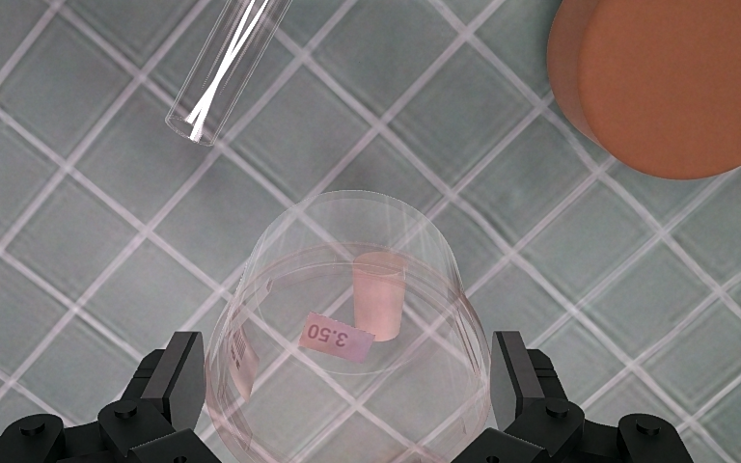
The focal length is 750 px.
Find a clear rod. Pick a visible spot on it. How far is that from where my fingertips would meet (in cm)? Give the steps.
Where the fingertips would meet: at (348, 353), depth ≈ 21.6 cm
Clear rod: at (224, 62), depth ≈ 26.2 cm
Forward = object depth - fingertip depth = 26.2 - 21.6 = 4.6 cm
Right of the fingertips ≈ -4.4 cm
Down from the fingertips ≈ -9.4 cm
Straight-line distance = √(forward² + right² + down²) = √(4.6² + (-4.4)² + (-9.4)²) = 11.4 cm
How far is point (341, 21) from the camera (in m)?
0.28
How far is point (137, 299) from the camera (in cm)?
31.3
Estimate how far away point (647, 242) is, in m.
0.31
